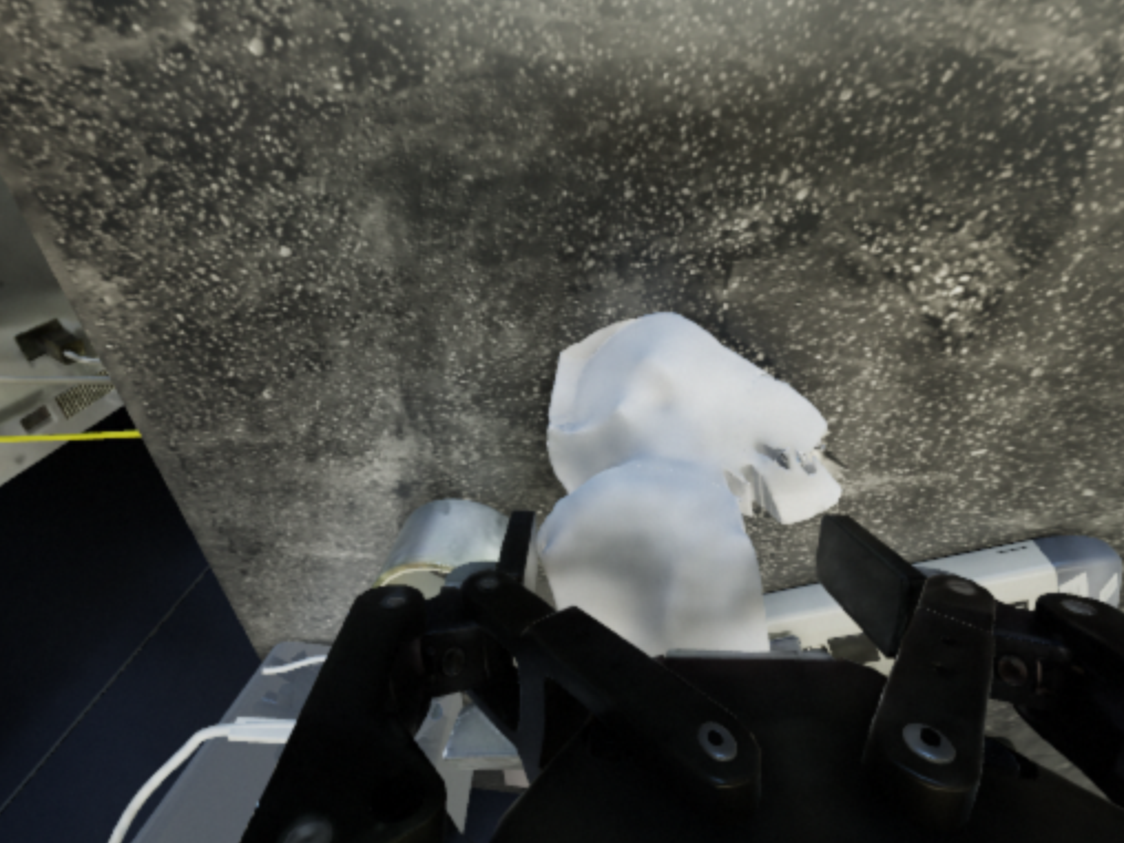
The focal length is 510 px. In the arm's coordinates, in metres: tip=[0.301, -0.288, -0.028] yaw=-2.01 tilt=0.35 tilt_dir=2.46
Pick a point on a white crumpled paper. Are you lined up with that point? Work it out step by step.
White crumpled paper: at (636, 423)
Where the gripper would land: (664, 497)
Gap right in the image ≈ -0.011 m
Gap up in the image ≈ 0.014 m
Image right, in the arm's axes = (cos(yaw), sin(yaw)) = (cos(-2.01), sin(-2.01)) = (-0.425, -0.905)
Image up, in the arm's axes = (-sin(yaw), cos(yaw)) = (0.905, -0.425)
Move = gap right · image right + gap up · image up = -0.011 · (-0.425, -0.905) + 0.014 · (0.905, -0.425) = (0.017, 0.004) m
Target = tip + move = (0.301, -0.288) + (0.017, 0.004) = (0.318, -0.284) m
Length of the move = √(0.017² + 0.004²) = 0.017 m
Lined up (within 0.02 m)? 0.017 < 0.02, so yes
